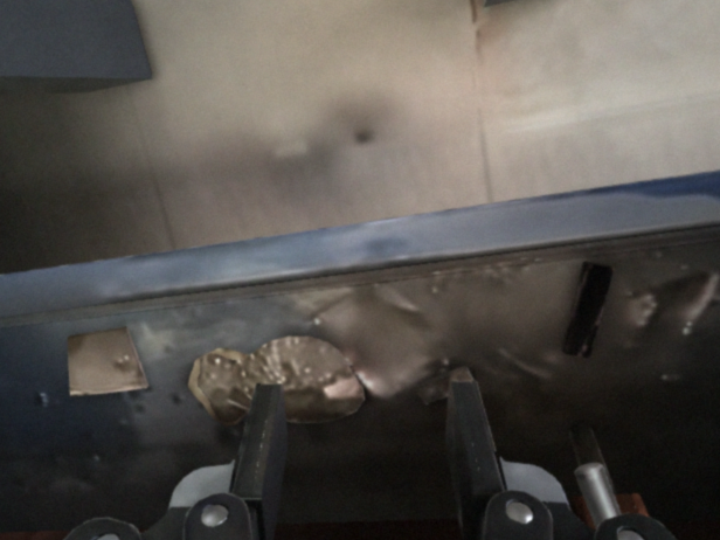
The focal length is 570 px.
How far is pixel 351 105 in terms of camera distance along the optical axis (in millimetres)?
841

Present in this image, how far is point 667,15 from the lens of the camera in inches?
29.04

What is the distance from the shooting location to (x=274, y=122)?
0.867m

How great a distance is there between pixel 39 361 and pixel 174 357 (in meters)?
0.115

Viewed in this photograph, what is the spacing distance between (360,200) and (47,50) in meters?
0.451

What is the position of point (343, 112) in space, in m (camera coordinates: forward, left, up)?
(0.846, 0.025, 0.235)

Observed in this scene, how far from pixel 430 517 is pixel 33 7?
2.201ft

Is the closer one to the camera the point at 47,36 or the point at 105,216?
the point at 47,36

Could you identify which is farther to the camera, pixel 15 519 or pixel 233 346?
pixel 15 519

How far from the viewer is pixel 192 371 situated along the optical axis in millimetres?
422

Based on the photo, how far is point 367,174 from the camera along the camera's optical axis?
0.869 m

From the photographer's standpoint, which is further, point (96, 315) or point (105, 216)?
point (105, 216)

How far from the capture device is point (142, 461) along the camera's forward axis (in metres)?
0.458

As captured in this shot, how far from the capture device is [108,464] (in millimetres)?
465

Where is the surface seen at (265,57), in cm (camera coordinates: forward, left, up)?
(84.0, 14.0, 31.5)

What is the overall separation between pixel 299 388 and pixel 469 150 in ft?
1.782

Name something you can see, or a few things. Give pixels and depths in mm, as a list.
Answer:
- small black bar (589, 309): 352 mm

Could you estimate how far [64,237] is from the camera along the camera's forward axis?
0.991 meters
